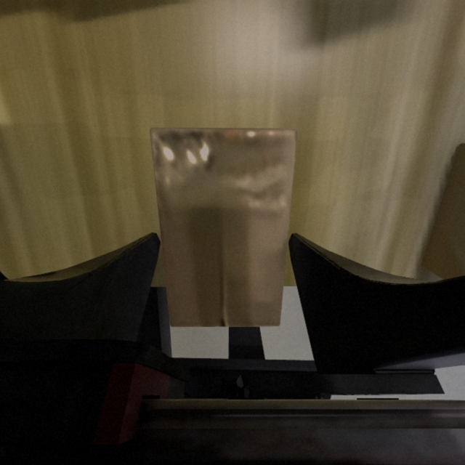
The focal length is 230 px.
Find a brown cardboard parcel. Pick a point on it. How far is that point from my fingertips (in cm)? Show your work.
Where the fingertips would meet: pixel (223, 230), depth ≈ 14.6 cm
Brown cardboard parcel: pixel (237, 269), depth ≈ 16.0 cm
Ahead = object depth - fingertip depth = 16.0 - 14.6 = 1.4 cm
Right of the fingertips ≈ 0.9 cm
Down from the fingertips ≈ 2.7 cm
Distance = sqrt(ahead^2 + right^2 + down^2) = sqrt(1.4^2 + 0.9^2 + 2.7^2) = 3.2 cm
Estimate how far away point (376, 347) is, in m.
0.068
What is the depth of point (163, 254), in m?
0.155
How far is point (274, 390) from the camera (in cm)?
6.8
